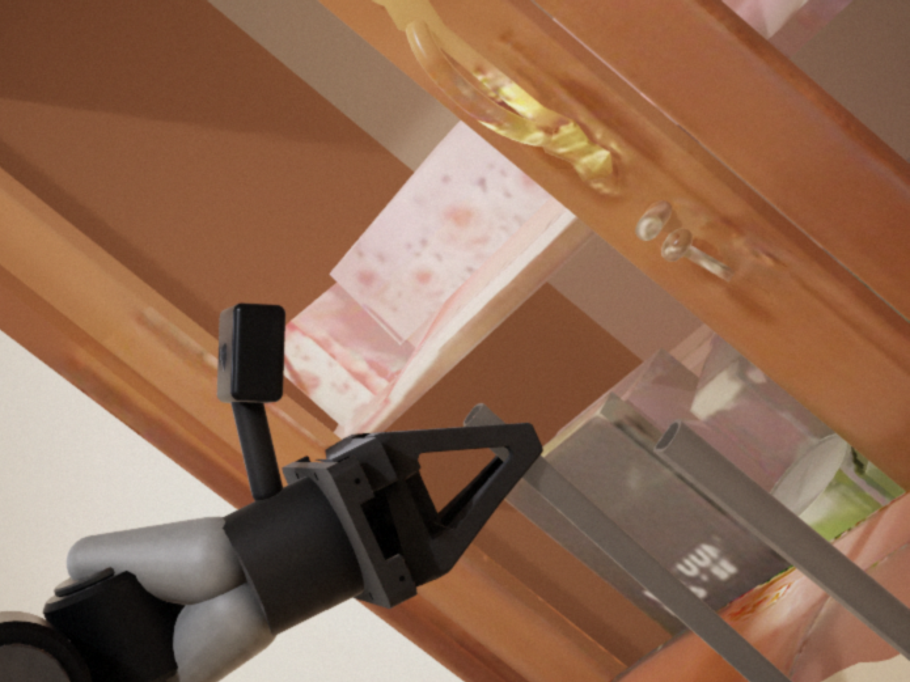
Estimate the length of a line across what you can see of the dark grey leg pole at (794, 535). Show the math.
Physical size ≈ 1.4 cm
Opposite edges: (779, 554), (806, 522)
Size in the image = √((806 − 779)² + (554 − 522)²) = 42 px
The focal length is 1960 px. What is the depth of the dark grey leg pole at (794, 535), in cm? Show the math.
Depth = focal length × physical size ÷ size in the image = 1960 × 1.4 ÷ 42 = 65.3 cm
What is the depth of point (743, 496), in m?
0.630
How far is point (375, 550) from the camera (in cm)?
81.6
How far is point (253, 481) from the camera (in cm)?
85.1
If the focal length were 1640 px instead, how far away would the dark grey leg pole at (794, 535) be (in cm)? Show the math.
Depth = focal length × physical size ÷ size in the image = 1640 × 1.4 ÷ 42 = 54.7 cm
